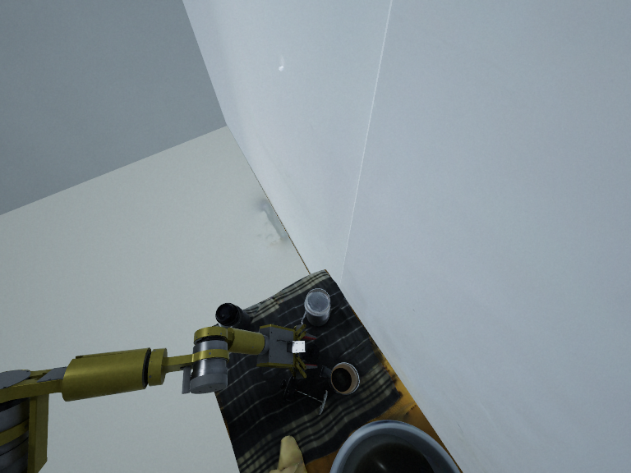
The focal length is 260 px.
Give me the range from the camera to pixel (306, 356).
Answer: 76.3 centimetres.
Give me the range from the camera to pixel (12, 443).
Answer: 37.4 centimetres.
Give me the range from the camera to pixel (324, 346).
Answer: 81.9 centimetres.
